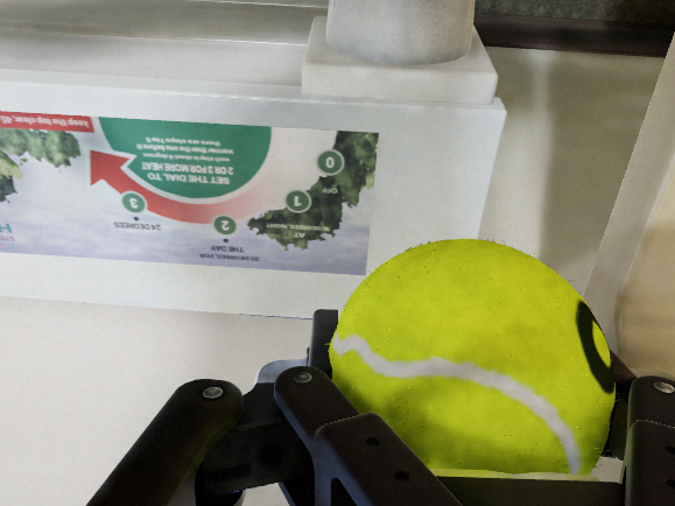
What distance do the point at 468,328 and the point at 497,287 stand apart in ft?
0.038

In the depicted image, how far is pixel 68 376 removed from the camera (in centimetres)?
26.1

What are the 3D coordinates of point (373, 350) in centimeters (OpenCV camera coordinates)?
(0.8, 2.0, 11.6)

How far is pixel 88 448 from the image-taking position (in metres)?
0.232

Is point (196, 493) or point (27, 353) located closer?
point (196, 493)

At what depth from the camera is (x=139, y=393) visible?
255 millimetres

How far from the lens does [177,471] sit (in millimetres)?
92

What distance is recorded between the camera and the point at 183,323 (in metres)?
0.291

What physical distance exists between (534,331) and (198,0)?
0.315m

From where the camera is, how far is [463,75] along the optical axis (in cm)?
21.8

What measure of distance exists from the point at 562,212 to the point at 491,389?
0.320 metres

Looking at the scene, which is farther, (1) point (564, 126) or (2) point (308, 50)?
(1) point (564, 126)

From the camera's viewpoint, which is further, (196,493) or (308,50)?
(308,50)

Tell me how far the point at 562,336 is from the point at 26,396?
0.776 ft

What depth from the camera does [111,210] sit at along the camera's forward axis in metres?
0.259

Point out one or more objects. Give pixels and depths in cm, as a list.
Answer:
- sticker [196,218]: 25.9 cm

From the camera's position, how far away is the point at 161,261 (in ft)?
0.907

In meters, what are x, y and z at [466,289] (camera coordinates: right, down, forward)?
(0.026, 0.007, 0.113)
